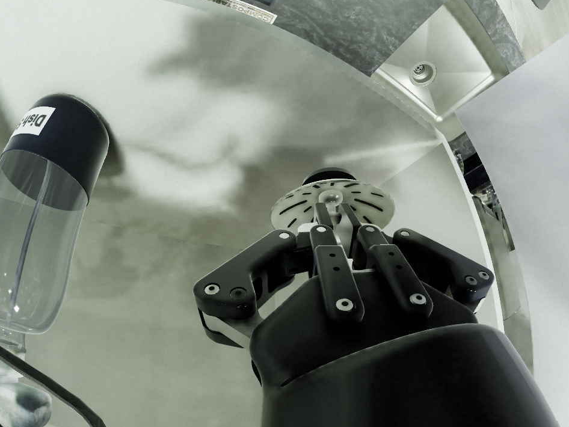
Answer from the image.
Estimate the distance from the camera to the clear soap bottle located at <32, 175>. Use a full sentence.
The range from the camera to the clear soap bottle located at <32, 175> is 83 millimeters.
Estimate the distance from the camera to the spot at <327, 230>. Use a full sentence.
The range from the camera to the spot at <327, 230> is 124 millimeters.
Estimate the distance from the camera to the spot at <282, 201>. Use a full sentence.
The range from the camera to the spot at <282, 201> is 157 millimeters.
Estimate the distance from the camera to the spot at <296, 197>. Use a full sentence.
The range from the camera to the spot at <296, 197> is 165 millimeters.
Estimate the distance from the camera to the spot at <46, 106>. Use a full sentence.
The range from the camera to the spot at <46, 106> is 94 millimeters.
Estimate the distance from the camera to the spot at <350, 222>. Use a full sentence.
The range from the camera to the spot at <350, 222> is 138 millimeters.
